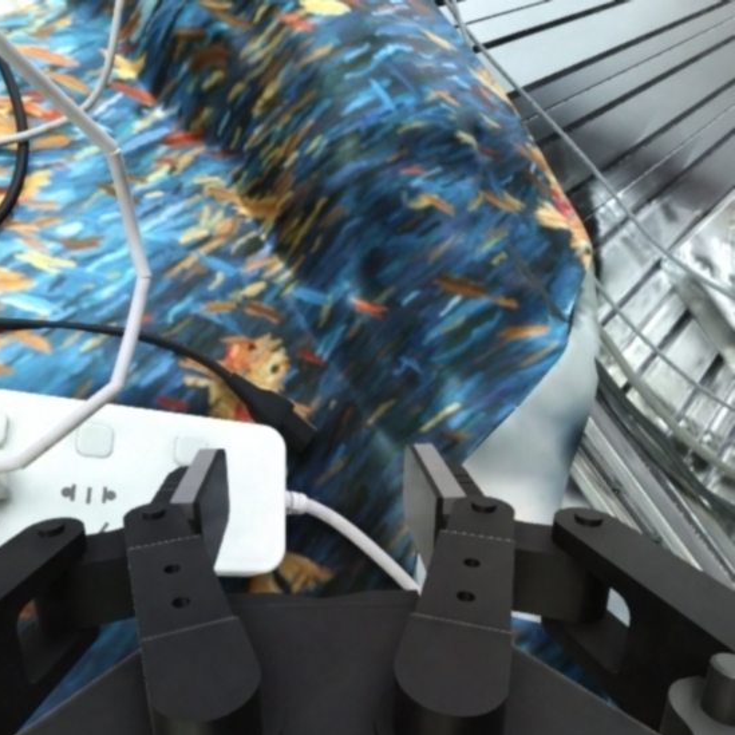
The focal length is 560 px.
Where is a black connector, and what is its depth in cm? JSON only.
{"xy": [260, 410], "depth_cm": 30.2}
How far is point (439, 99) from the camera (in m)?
0.327
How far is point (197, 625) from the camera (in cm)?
7.2
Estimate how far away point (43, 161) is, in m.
0.307
